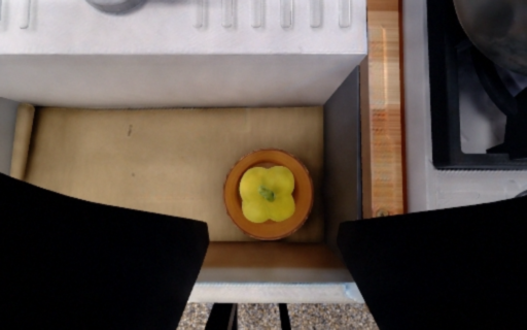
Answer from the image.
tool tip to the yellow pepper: 5.5 centimetres
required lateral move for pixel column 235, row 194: left
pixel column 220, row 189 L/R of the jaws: left
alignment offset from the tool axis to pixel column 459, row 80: right by 10.6 centimetres, then up by 6.3 centimetres
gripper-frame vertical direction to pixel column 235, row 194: down
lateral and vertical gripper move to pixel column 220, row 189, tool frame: left by 5.0 centimetres, then down by 4.4 centimetres
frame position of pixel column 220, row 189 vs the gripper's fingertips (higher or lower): higher
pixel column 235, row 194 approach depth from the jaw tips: 10.5 centimetres
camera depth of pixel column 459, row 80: 11.2 centimetres
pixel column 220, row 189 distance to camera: 21.3 centimetres
